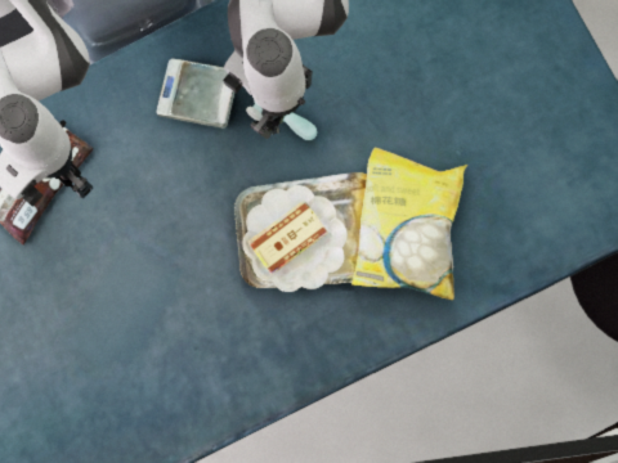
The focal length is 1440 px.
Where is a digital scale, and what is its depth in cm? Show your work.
Position in the image: (195, 94)
Opposite edges: (162, 86), (232, 99)
Apparent span = √((232 − 162)² + (99 − 86)²) = 71 px
Real span ≈ 12.9 cm
Distance = focal length × real span ÷ apparent span = 1440 × 12.9 ÷ 71 = 261.6 cm
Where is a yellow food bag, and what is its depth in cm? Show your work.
Position in the image: (394, 256)
Opposite edges: (403, 287), (420, 164)
Apparent span = √((420 − 403)² + (287 − 164)²) = 124 px
Real span ≈ 21.4 cm
Distance = focal length × real span ÷ apparent span = 1440 × 21.4 ÷ 124 = 248.5 cm
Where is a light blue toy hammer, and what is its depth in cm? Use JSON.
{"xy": [305, 130], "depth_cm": 246.1}
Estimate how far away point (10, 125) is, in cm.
205.8
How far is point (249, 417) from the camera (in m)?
2.403
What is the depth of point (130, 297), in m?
2.469
